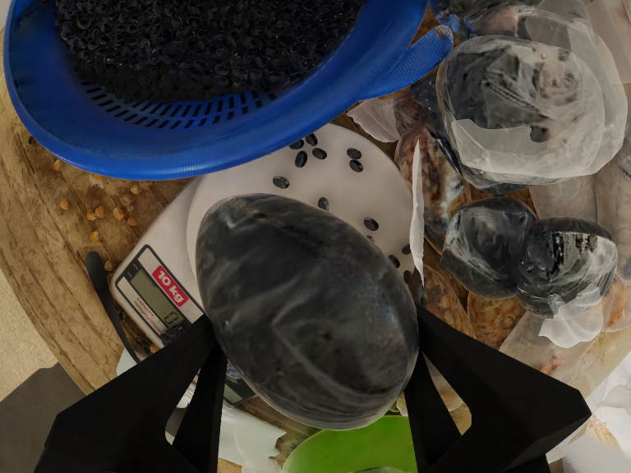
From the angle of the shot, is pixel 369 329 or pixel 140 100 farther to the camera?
pixel 140 100

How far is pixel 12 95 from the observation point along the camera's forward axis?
101mm

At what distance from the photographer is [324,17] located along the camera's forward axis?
157 mm

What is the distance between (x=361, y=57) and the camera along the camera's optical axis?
10.9 centimetres

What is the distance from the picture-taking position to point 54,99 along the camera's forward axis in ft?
0.398

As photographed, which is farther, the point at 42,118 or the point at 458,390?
the point at 42,118

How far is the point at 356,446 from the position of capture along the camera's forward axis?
20.4 centimetres

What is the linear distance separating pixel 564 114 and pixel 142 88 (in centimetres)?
22.8

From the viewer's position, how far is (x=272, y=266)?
81 millimetres

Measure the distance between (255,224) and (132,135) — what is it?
106 mm

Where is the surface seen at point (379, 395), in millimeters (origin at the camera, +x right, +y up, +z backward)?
(18, -45, -78)

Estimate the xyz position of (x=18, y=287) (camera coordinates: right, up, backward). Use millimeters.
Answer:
(-338, -57, -226)

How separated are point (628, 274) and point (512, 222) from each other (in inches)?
3.91

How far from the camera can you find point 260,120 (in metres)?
0.118

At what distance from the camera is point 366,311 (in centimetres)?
7.8

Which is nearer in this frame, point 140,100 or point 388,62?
point 388,62

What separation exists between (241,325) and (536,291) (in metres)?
0.161
